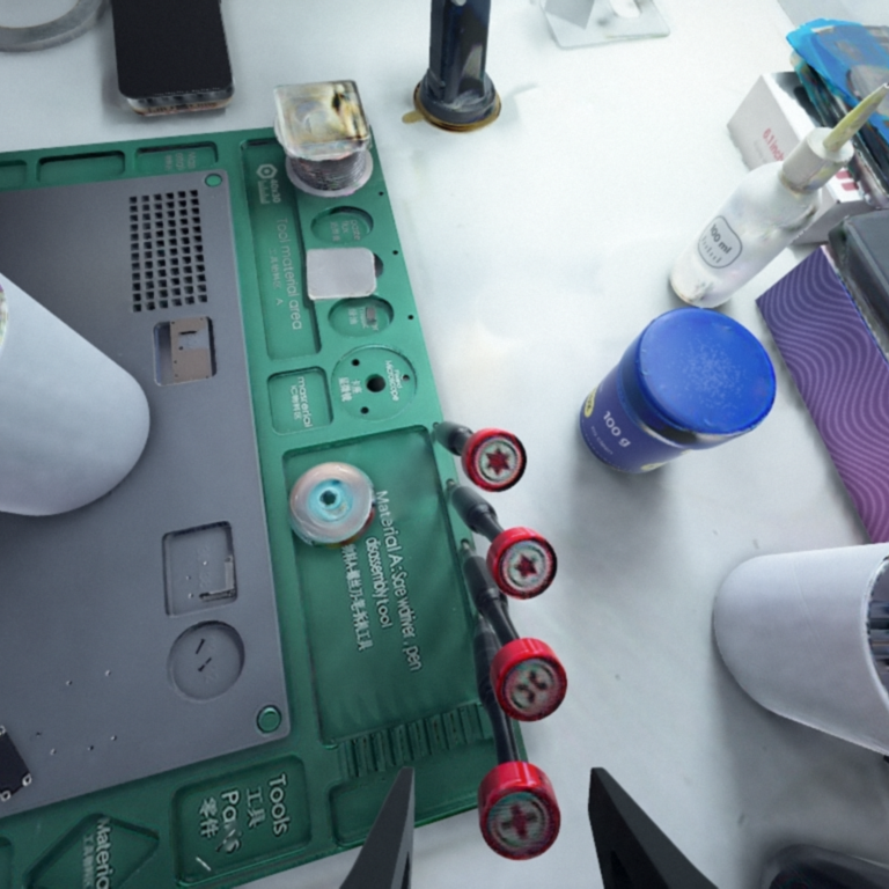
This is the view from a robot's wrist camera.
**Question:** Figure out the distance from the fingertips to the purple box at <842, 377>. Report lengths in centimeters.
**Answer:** 29.2 centimetres

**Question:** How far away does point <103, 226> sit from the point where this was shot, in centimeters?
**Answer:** 25.5 centimetres

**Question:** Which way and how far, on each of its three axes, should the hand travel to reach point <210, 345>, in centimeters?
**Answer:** left 14.3 centimetres / up 11.0 centimetres / forward 15.7 centimetres

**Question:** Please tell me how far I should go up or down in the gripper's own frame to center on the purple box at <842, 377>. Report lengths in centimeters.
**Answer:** up 9.1 centimetres

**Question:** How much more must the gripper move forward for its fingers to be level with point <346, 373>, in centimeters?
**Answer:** 15.7 centimetres

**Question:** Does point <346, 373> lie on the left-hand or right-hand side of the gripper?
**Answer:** left

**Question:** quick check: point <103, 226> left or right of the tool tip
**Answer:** left

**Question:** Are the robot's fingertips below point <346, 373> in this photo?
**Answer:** yes

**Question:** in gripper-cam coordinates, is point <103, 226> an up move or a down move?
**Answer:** up

